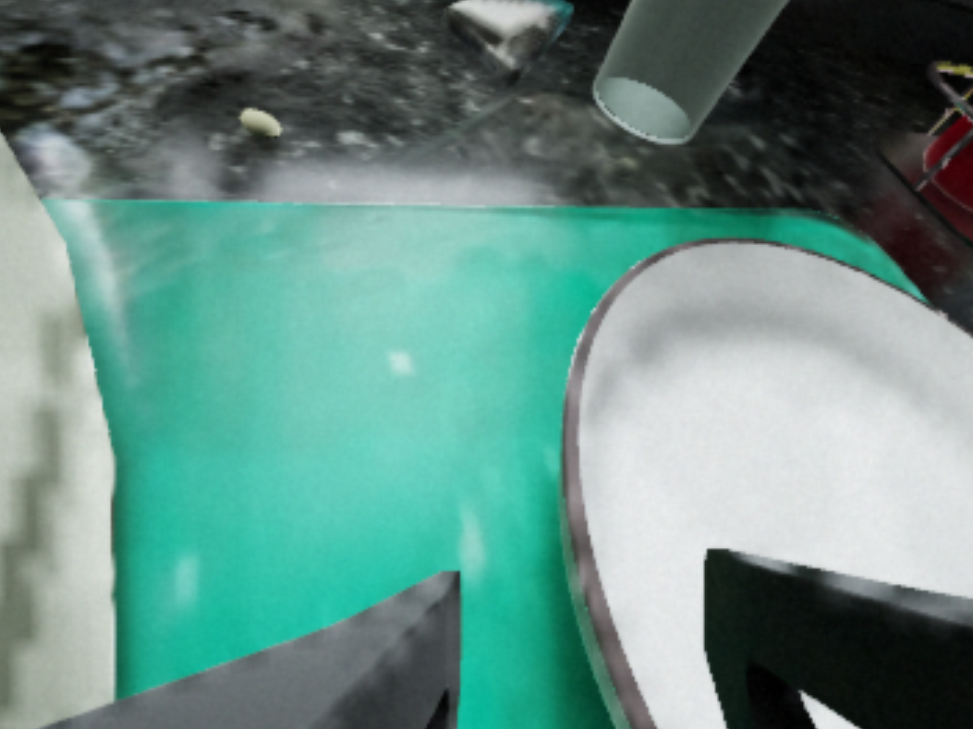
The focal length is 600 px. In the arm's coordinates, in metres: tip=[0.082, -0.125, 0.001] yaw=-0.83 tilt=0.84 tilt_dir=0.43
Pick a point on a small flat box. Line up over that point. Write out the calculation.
Small flat box: at (480, 20)
Where the gripper would land: (468, 681)
Offset right in the image ≈ -0.010 m, ignoring height (the point only appears right of the landing spot because of the viewpoint)
Offset up in the image ≈ 0.281 m
Image right, in the arm's axes = (cos(yaw), sin(yaw)) = (cos(-0.83), sin(-0.83)) = (0.675, -0.738)
Image up, in the arm's axes = (-sin(yaw), cos(yaw)) = (0.738, 0.675)
Move = offset right × image right + offset up × image up = -0.010 × (0.675, -0.738) + 0.281 × (0.738, 0.675) = (0.201, 0.197) m
New position = tip + move = (0.082, -0.125) + (0.201, 0.197) = (0.283, 0.072) m
Length of the move = √(0.201² + 0.197²) = 0.281 m
Already lined up (within 0.02 m)? 0.281 ≥ 0.02, so no
